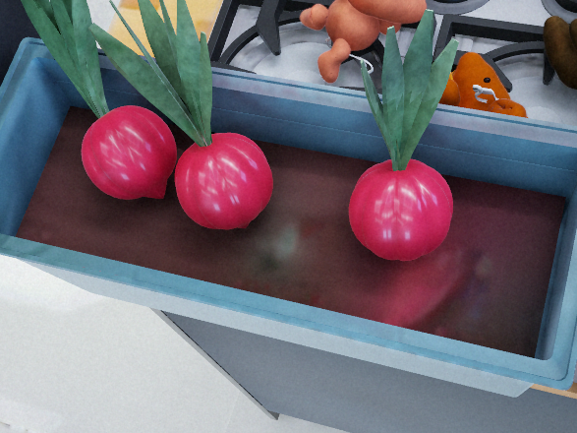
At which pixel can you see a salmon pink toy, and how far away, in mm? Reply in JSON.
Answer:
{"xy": [360, 13], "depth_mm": 496}

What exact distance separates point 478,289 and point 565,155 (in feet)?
0.21

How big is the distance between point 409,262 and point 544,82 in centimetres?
18.8

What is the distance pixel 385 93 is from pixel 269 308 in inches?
3.55

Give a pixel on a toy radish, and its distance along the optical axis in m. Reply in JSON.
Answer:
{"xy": [141, 145], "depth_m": 0.366}

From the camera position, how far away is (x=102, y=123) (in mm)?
371

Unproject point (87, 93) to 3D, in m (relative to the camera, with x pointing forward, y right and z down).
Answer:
(0.379, -0.086, -0.053)

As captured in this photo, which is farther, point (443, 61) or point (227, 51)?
point (227, 51)

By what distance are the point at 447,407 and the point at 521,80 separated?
0.28m

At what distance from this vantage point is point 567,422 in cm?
60.7

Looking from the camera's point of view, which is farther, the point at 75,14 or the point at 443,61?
the point at 75,14

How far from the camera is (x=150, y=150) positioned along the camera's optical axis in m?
0.37

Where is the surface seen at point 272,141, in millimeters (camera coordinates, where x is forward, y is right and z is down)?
(400, -7, -34)

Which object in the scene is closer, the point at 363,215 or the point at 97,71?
the point at 363,215

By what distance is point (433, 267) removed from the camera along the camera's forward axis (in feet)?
1.19

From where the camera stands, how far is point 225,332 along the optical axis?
2.155 feet

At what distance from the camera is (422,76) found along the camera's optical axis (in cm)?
31.3

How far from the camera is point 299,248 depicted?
14.78 inches

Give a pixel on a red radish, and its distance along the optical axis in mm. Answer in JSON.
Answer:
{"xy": [234, 197], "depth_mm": 354}

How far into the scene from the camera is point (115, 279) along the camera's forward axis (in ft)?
1.13
